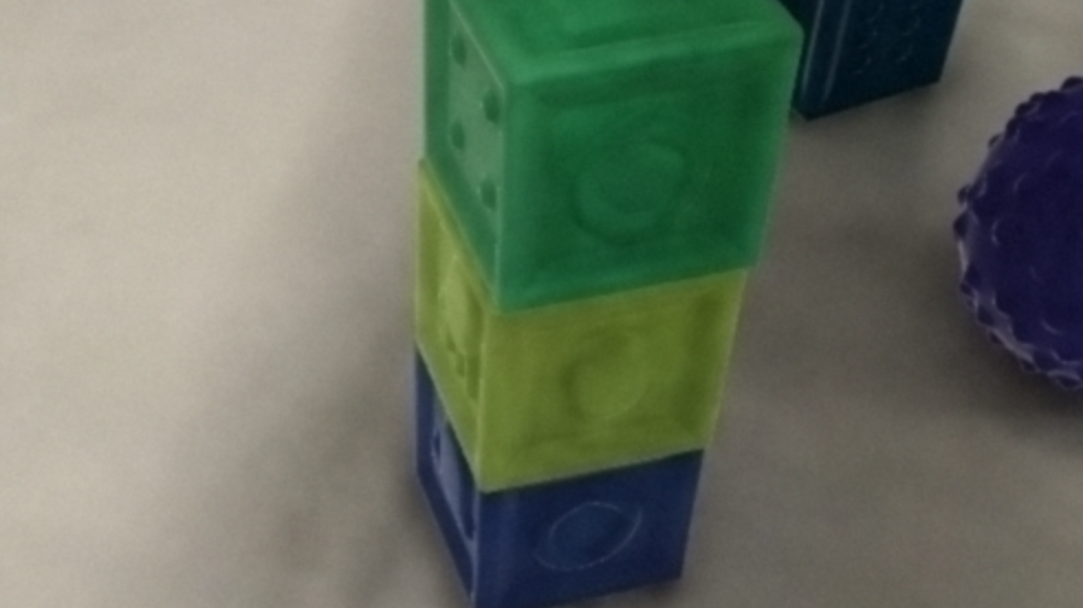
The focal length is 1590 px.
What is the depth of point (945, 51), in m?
0.532
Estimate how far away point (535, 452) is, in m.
0.343
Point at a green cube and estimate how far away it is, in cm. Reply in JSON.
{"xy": [663, 104], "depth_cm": 28.4}
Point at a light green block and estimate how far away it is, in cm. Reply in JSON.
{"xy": [524, 371], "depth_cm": 32.5}
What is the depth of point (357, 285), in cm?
48.1
